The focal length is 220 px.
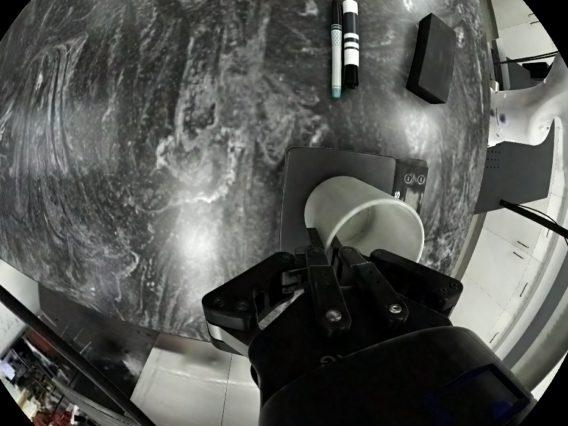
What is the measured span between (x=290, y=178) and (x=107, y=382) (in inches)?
8.57

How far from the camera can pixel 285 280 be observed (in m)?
0.118

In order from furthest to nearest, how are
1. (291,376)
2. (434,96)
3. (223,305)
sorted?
(434,96) → (223,305) → (291,376)

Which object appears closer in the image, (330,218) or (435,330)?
(435,330)

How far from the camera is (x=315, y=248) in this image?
12.8 centimetres

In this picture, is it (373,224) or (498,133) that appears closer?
(373,224)

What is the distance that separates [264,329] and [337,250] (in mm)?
76

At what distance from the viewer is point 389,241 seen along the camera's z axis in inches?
7.47

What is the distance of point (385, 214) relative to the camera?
0.652ft

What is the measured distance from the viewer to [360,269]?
0.098 meters

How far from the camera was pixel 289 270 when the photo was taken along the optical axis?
11.7 centimetres

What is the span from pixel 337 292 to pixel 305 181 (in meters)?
0.160

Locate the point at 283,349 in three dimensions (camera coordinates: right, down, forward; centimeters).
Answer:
(0.0, 4.4, 6.3)

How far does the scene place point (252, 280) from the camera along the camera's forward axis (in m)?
0.097

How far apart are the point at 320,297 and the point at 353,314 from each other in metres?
0.016

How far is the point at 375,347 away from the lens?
0.038 metres

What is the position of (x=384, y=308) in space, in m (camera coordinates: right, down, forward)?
(0.037, 0.035, 0.071)
